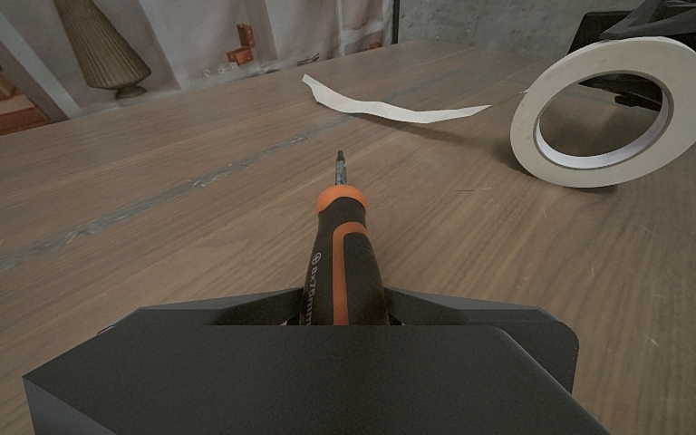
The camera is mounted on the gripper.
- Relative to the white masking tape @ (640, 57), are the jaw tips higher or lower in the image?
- lower
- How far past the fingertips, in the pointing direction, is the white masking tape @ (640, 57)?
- 73 millimeters
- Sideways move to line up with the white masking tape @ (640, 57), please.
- 205 millimeters right
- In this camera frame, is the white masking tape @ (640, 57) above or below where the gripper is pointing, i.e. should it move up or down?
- up
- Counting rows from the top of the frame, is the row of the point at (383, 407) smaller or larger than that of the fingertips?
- larger
